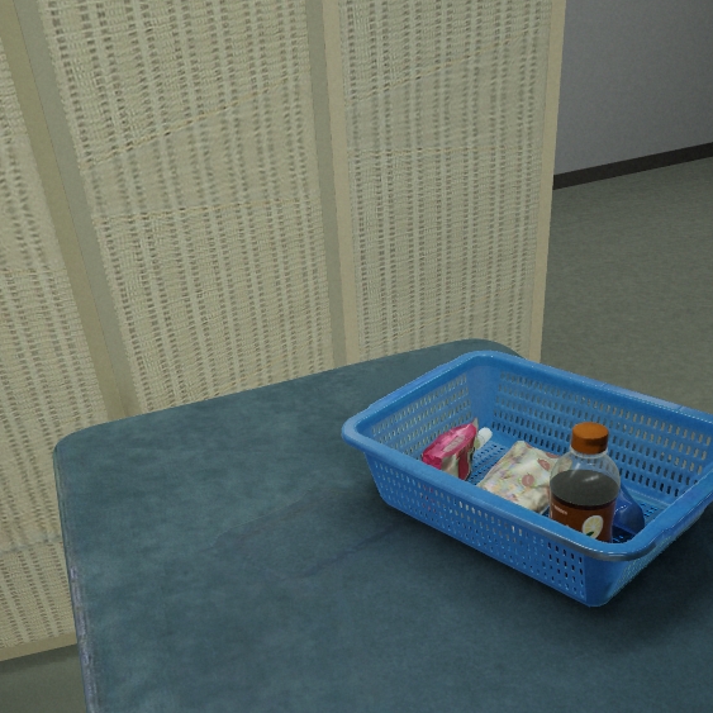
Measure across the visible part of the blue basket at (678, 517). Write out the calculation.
Physical span ≈ 35.5 cm
Opposite edges: (348, 419), (693, 523)
Apparent span = √((693 − 348)² + (523 − 419)²) = 360 px
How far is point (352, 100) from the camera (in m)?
1.489
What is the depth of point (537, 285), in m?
1.815
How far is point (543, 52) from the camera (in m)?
1.558
